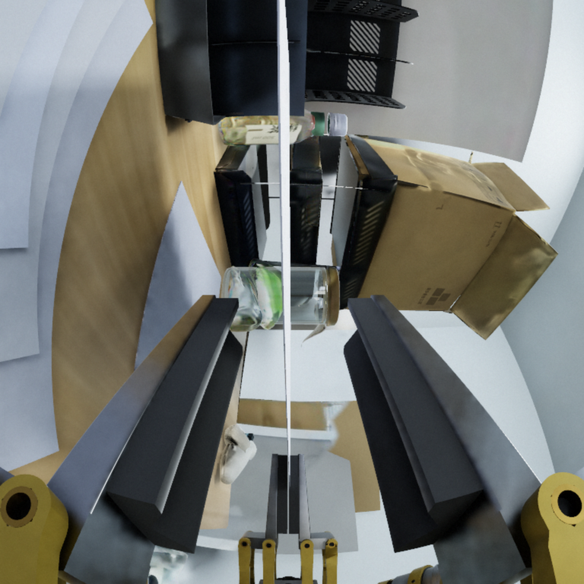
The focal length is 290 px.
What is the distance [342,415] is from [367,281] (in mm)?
1276

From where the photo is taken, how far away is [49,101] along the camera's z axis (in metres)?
0.077

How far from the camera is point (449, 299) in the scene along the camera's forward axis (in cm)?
62.7

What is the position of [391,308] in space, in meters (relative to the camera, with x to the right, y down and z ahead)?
(0.028, 0.005, 0.078)

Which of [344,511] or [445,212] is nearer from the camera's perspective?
[445,212]

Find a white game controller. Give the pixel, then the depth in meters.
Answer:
(231, 467), 0.377 meters

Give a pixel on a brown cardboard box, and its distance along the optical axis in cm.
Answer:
[473,226], 45.5 cm

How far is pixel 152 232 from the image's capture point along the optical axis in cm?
21.6

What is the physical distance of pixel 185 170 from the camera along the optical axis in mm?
277

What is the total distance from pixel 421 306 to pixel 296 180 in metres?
0.443

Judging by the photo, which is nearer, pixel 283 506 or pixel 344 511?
pixel 283 506

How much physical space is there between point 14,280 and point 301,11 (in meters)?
0.297

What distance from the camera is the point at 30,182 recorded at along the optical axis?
0.078 metres

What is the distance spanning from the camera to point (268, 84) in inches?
9.17

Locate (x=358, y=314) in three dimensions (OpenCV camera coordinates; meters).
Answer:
(0.018, 0.006, 0.077)

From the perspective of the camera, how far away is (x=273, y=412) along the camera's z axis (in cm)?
159.5

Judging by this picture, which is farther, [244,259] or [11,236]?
[244,259]

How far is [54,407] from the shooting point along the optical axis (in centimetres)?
9.9

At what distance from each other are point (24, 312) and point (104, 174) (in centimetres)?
10.0
